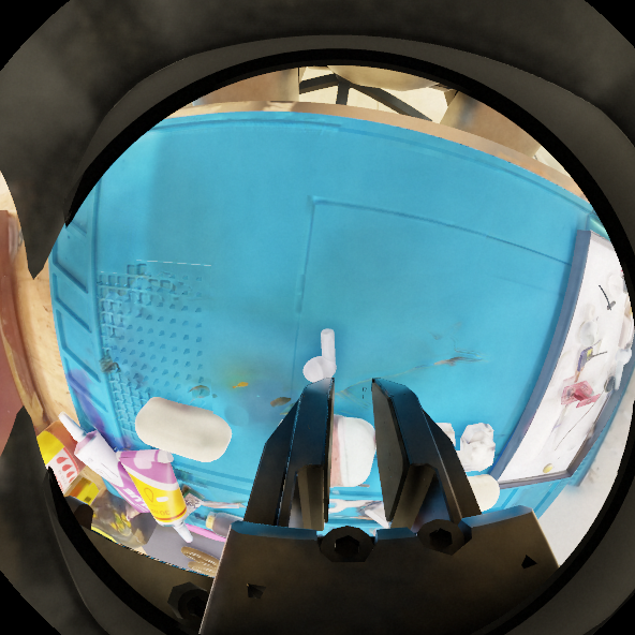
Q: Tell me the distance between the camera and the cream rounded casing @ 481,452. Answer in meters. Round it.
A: 0.13 m.
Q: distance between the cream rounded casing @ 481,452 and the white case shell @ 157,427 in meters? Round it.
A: 0.18 m.
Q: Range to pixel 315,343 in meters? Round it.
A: 0.13 m.
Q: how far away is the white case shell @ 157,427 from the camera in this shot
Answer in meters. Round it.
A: 0.13 m.
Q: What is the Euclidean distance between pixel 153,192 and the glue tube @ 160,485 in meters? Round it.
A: 0.18 m.
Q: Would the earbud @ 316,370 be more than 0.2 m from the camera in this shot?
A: No.
